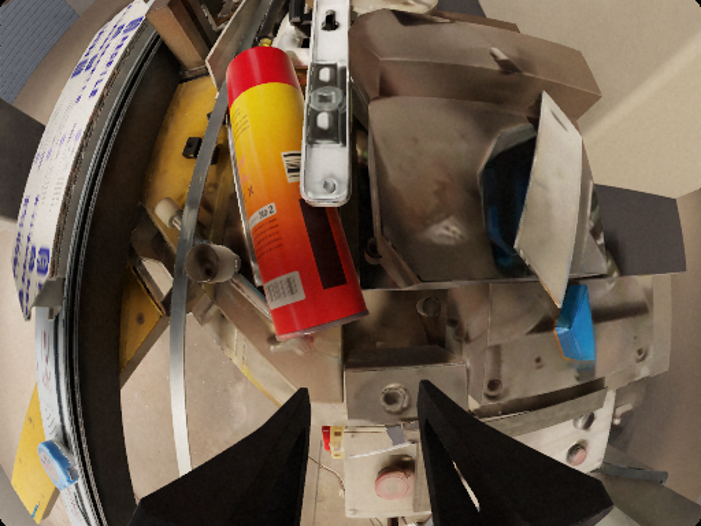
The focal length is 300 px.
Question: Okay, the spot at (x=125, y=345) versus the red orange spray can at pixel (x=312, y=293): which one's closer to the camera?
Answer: the red orange spray can at pixel (x=312, y=293)

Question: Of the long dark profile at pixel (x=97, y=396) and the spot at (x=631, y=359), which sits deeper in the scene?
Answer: the long dark profile at pixel (x=97, y=396)

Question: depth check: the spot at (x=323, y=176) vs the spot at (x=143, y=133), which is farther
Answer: the spot at (x=143, y=133)

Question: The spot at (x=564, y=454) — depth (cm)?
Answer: 25.6 cm

